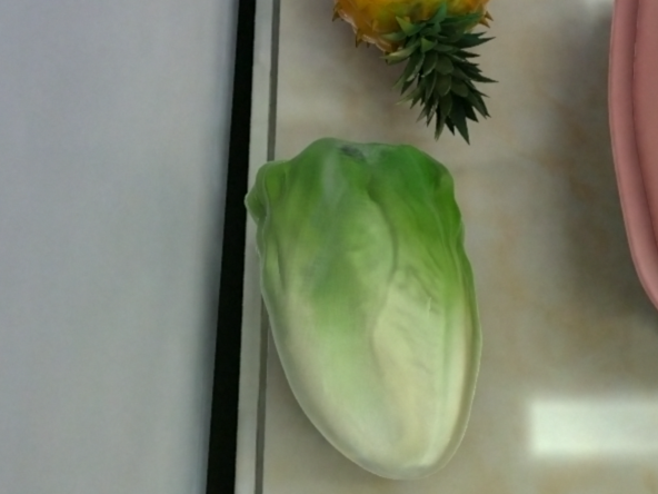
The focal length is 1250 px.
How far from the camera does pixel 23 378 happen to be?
12.83 inches

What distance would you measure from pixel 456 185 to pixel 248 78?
0.192 meters

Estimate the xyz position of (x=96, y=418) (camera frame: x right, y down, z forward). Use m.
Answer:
(-0.077, 0.057, 0.417)

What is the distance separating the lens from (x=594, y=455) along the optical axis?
0.664 m

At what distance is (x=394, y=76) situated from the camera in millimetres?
760

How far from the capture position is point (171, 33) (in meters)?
0.569

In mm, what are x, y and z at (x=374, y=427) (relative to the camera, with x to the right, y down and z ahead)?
(21, 85, 591)

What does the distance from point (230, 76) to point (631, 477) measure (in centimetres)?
36.8

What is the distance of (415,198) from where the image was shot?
630 millimetres

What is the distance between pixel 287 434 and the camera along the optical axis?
67.4 cm

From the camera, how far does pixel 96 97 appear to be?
1.343ft

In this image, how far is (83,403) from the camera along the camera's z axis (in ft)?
1.305

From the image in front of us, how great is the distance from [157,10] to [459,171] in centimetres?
25.9

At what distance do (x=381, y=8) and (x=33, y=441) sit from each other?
1.362ft

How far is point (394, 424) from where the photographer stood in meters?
0.592

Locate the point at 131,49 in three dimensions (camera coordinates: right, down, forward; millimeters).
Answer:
(-73, -73, 471)

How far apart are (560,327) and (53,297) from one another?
39.6 cm

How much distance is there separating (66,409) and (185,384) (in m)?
0.263
